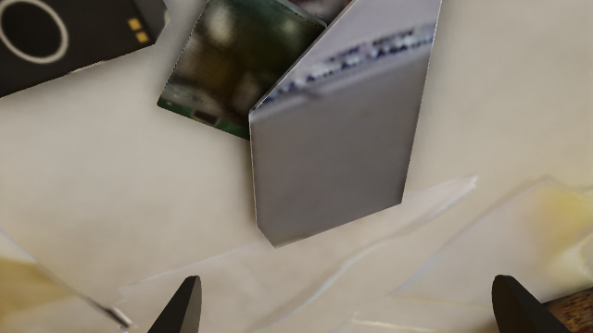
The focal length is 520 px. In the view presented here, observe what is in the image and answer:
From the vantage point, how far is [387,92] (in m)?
0.106

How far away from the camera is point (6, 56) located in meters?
0.099

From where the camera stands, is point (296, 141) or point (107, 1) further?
point (296, 141)

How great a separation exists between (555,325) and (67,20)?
9.3 centimetres

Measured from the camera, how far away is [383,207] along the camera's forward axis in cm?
13.1

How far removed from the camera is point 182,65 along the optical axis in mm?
107

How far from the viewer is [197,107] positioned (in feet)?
0.375

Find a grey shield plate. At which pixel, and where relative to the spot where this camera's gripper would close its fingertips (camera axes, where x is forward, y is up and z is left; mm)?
(368, 57), offset (12, 41, -5)

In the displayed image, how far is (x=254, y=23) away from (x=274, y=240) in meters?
0.063

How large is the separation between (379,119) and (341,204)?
0.092 ft

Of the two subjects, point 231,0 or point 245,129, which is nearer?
point 231,0

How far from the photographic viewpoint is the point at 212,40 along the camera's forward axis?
0.103m

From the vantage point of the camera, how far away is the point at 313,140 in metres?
0.115

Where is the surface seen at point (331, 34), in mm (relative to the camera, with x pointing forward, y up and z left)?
(97, 25, -6)

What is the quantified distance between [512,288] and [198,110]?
7.2 centimetres

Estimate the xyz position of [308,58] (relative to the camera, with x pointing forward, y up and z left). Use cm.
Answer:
(10.1, 2.1, -0.2)

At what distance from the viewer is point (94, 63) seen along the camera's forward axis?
0.323 feet
